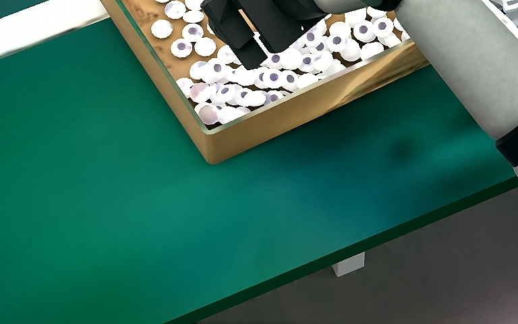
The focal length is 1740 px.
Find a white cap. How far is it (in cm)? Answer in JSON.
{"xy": [184, 44], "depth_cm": 155.9}
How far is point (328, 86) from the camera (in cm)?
150.2
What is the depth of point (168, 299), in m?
1.463
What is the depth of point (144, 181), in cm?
151.6
